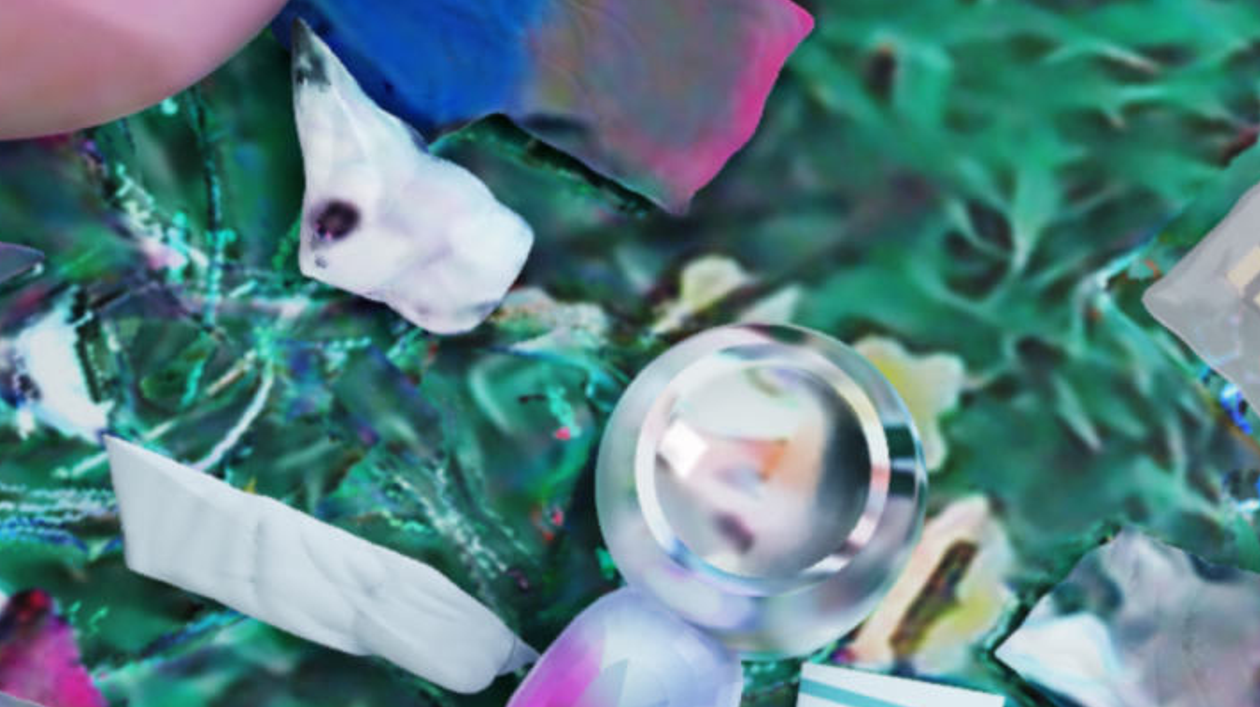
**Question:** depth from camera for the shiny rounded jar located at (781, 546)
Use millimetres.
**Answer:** The depth is 578 mm.

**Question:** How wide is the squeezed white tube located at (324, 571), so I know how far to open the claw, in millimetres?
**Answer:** Close to 20 mm.

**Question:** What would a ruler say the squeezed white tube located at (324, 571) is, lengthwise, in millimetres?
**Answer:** 76 mm.

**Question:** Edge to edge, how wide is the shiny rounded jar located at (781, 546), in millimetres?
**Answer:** 59 mm

